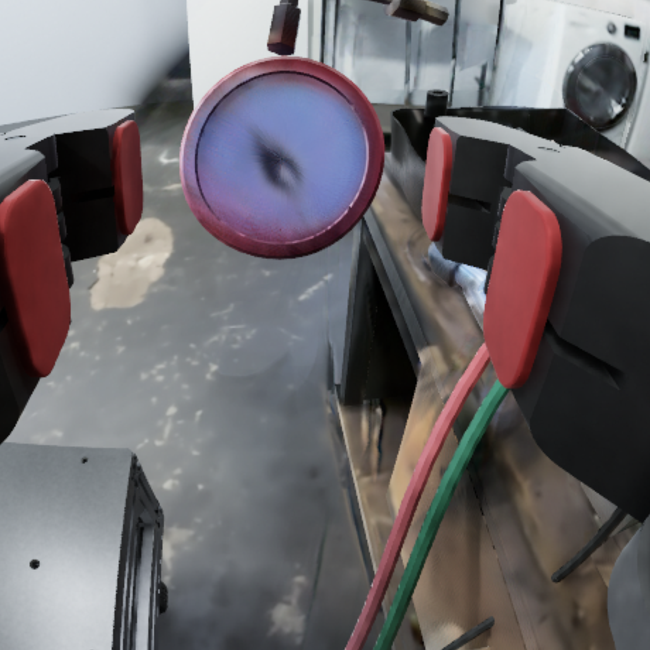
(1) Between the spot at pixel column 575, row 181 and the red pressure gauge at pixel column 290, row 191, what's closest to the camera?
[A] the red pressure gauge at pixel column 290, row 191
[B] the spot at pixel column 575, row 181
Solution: B
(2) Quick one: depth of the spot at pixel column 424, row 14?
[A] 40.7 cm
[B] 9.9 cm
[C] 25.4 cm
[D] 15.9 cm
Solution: D
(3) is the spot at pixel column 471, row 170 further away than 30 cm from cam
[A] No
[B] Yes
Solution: A
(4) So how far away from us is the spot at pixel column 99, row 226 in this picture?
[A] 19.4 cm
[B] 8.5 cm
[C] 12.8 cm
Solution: C
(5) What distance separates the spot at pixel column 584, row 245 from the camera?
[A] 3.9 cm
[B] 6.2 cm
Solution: B
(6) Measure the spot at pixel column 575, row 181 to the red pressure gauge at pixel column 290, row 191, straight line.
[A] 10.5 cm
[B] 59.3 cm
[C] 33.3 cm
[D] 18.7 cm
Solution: A
